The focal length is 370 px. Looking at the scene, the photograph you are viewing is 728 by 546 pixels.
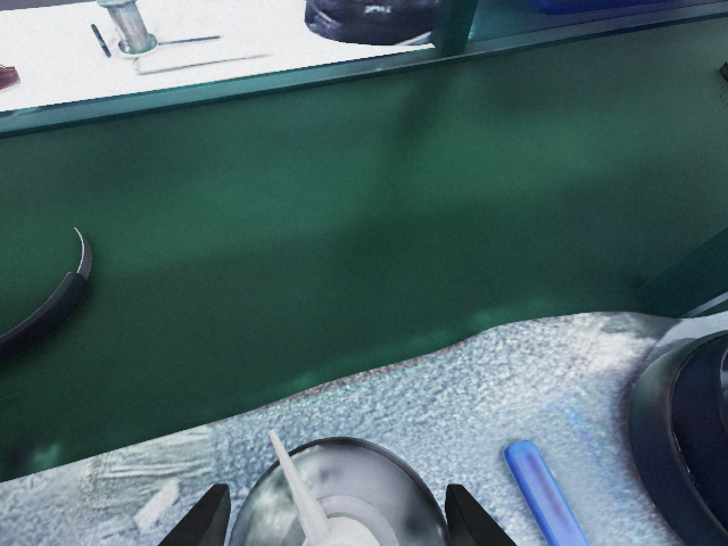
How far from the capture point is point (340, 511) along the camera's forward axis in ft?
0.336

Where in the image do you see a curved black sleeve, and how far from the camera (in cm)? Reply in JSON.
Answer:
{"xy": [46, 319], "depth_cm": 29.7}

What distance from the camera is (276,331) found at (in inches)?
12.80

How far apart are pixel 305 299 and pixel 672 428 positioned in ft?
0.934

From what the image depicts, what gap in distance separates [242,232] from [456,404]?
10.34 inches

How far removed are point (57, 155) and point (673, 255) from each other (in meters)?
0.702

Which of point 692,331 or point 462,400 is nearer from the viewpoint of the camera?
point 462,400

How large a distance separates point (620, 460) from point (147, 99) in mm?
630

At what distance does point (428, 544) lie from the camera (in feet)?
0.348

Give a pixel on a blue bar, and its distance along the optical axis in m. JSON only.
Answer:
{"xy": [539, 503], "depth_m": 0.250}

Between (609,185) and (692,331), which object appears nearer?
(692,331)

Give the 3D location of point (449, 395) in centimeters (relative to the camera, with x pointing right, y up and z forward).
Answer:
(6.6, -9.5, 29.2)

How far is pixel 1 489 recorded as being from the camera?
0.778ft

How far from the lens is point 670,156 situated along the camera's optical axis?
0.475 meters

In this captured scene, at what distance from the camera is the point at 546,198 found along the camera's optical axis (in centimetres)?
42.8

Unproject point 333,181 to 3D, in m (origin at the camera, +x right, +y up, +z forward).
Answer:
(-0.037, 0.107, 0.425)

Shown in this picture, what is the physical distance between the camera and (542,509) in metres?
0.248

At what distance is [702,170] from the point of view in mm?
465
